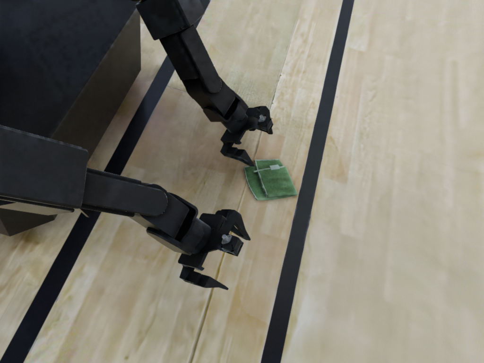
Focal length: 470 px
The span of the green cloth from edge to edge is 0.112 m.
